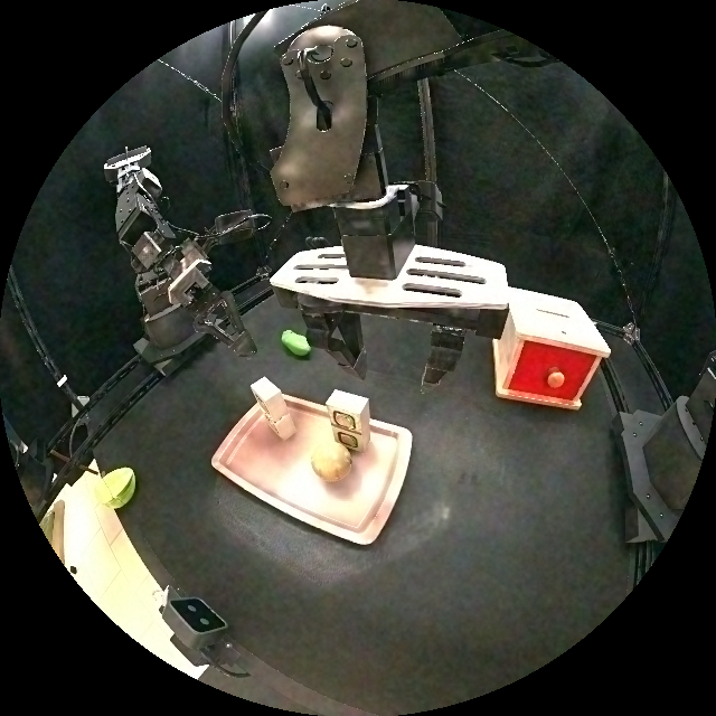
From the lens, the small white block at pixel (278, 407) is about 26.0 centimeters away.
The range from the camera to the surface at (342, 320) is 20.5 centimeters.
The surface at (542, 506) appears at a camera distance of 18.1 centimeters.
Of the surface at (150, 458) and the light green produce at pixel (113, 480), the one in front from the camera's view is the light green produce at pixel (113, 480).
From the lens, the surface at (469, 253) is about 51.1 centimeters away.
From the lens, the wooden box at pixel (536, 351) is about 25.6 centimeters away.
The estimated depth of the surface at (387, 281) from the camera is 12.7 centimeters.
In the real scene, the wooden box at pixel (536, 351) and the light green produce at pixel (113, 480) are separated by 58.8 centimeters, point to point.
